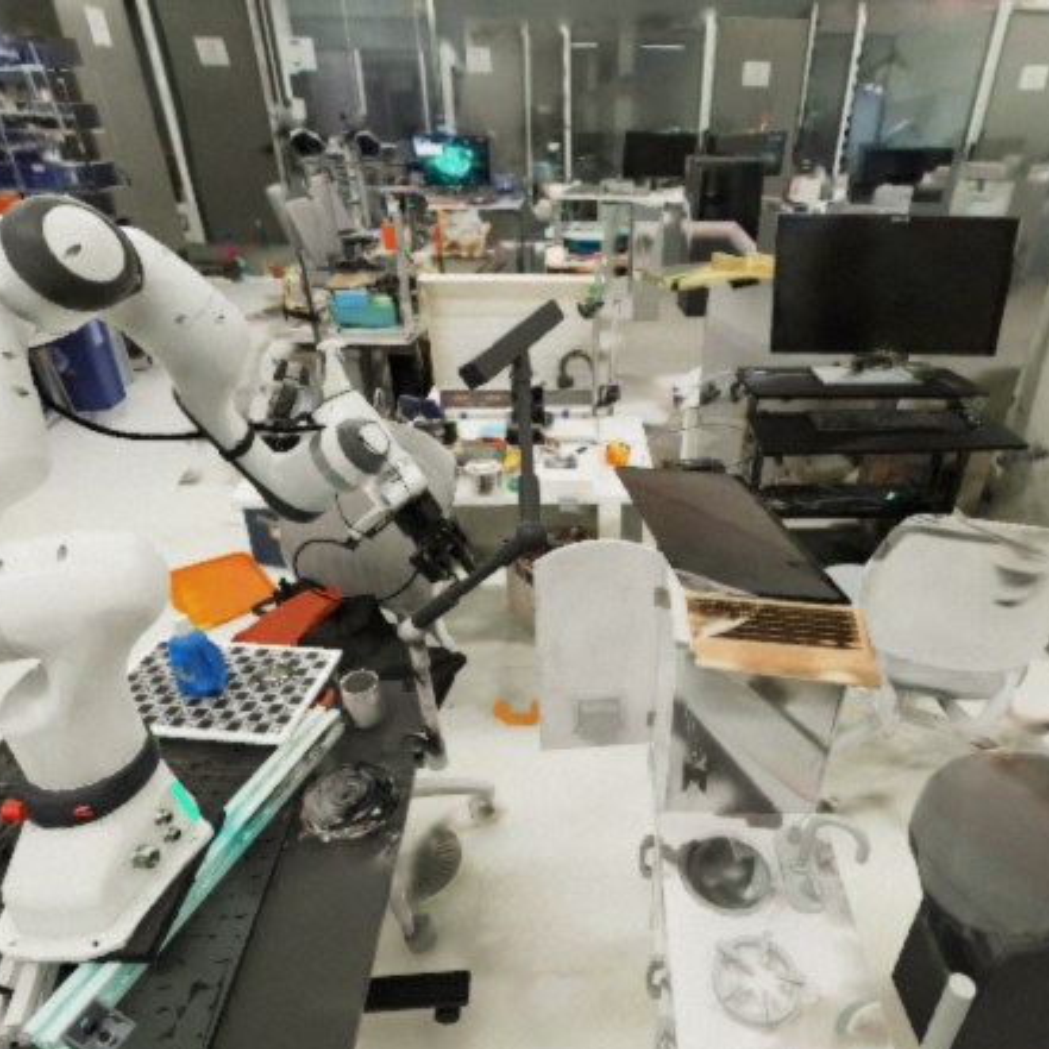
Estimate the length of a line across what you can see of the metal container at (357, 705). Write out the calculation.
True size ≈ 8.5 cm
Edge pixels: (360, 670), (365, 727)
Size in pixels = √((365 − 360)² + (727 − 670)²) = 57 px
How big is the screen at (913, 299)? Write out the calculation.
True size ≈ 78.7 cm
Edge pixels: (773, 297), (1005, 301)
Size in pixels = √((1005 − 773)² + (301 − 297)²) = 232 px
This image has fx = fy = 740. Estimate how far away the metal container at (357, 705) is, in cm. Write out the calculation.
Depth = focal length × true size / size in pixels = 740 × 8.5 / 57 = 110.4 cm
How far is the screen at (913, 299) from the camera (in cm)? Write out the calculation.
Depth = focal length × true size / size in pixels = 740 × 78.7 / 232 = 251.0 cm
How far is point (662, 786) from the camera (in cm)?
152.9
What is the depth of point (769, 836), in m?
1.330
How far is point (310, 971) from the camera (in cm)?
80.5
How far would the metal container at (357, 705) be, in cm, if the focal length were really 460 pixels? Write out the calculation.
Depth = focal length × true size / size in pixels = 460 × 8.5 / 57 = 68.6 cm
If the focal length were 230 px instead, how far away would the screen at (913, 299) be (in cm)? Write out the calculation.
Depth = focal length × true size / size in pixels = 230 × 78.7 / 232 = 78.0 cm
